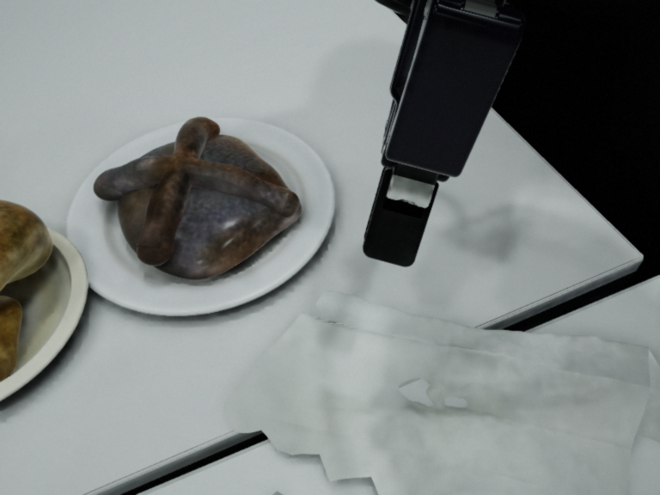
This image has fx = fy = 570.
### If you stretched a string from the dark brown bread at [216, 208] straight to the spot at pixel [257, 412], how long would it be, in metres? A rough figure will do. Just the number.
0.13

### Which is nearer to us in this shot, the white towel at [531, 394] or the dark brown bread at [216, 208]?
white towel

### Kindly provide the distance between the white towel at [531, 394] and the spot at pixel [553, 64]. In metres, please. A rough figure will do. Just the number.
0.46

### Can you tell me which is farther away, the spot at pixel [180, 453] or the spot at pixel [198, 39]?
spot at pixel [198, 39]

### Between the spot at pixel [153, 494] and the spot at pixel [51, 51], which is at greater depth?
spot at pixel [51, 51]

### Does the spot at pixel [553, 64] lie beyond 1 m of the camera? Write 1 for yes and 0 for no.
0

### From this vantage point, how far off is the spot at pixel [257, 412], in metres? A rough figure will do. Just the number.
0.32

